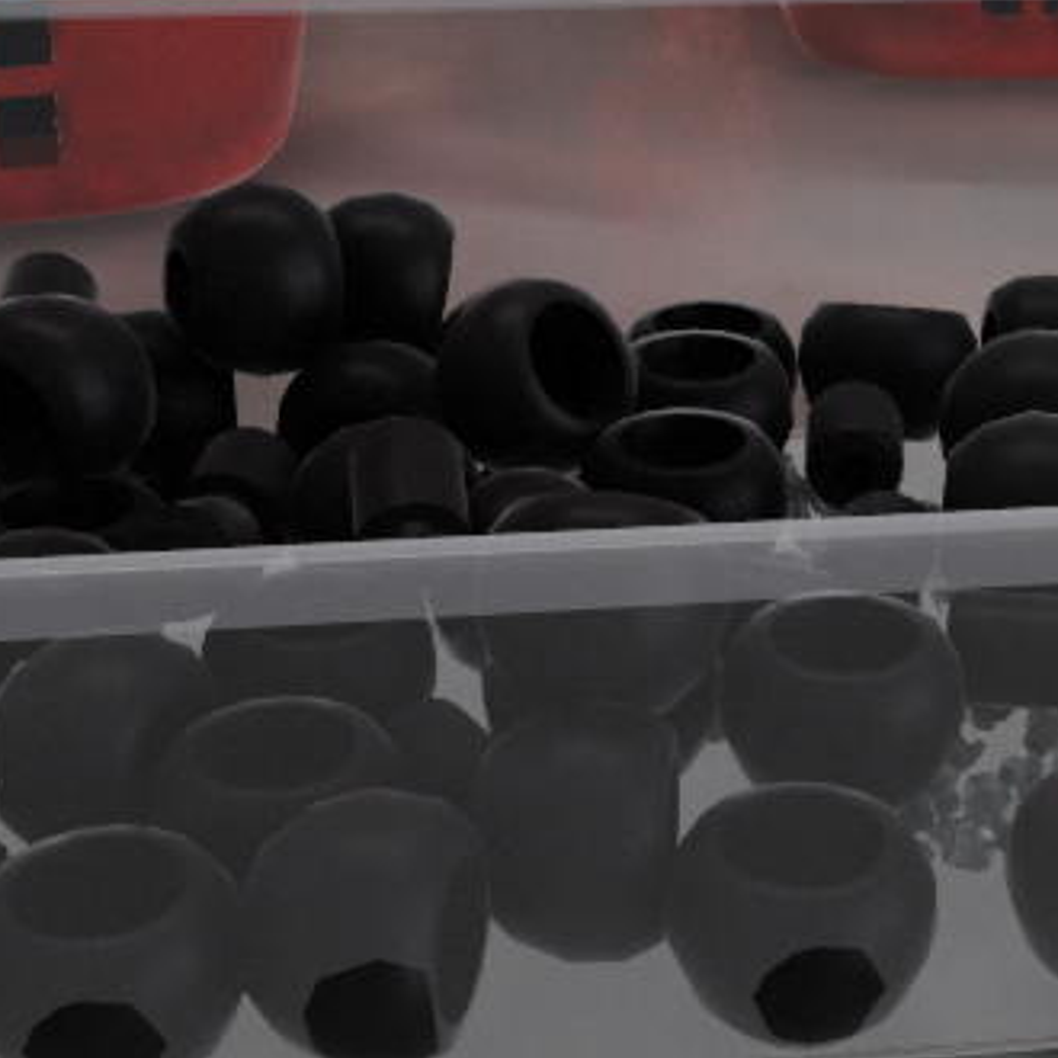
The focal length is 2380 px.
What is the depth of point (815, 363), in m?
0.23
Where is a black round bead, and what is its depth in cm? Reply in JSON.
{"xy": [91, 370], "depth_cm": 19.8}
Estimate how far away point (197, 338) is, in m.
0.21
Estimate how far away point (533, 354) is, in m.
0.21
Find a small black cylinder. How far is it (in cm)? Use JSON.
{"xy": [867, 428], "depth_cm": 21.3}
